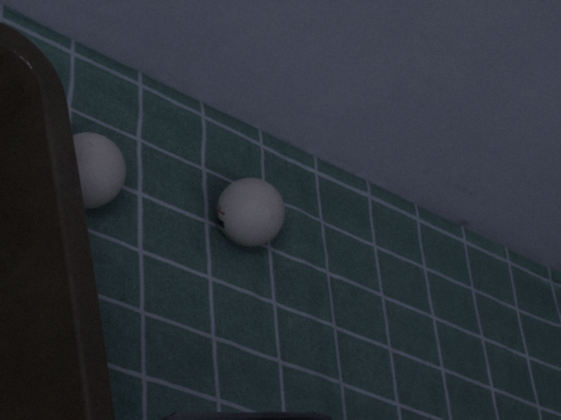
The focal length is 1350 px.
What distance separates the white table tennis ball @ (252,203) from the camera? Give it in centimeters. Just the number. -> 76.8
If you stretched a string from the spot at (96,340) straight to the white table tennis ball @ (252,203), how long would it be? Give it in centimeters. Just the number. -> 23.0
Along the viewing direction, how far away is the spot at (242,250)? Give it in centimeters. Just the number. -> 79.6
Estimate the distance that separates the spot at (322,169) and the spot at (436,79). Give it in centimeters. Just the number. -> 10.0
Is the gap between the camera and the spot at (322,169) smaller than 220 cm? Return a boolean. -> true
